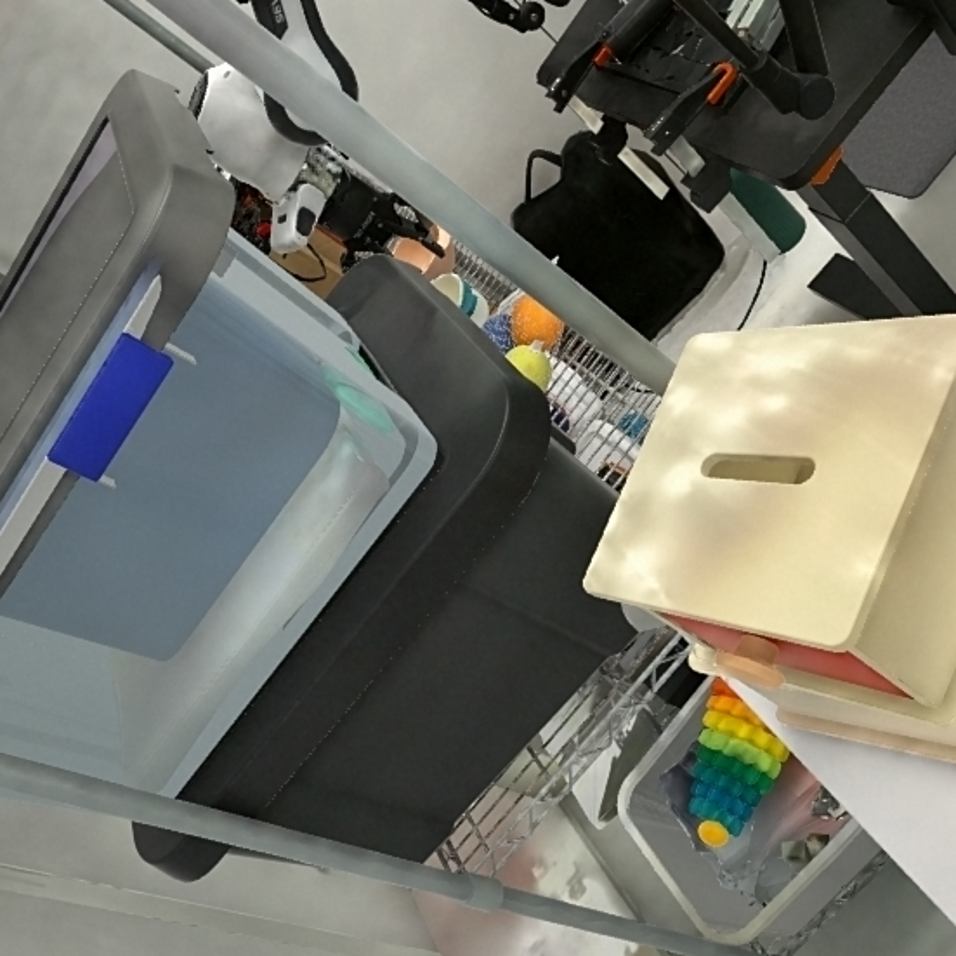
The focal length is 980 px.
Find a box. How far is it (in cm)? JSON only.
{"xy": [809, 483], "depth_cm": 46.7}
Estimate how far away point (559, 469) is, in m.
0.802
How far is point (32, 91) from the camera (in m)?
1.690
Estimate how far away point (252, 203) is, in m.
1.644
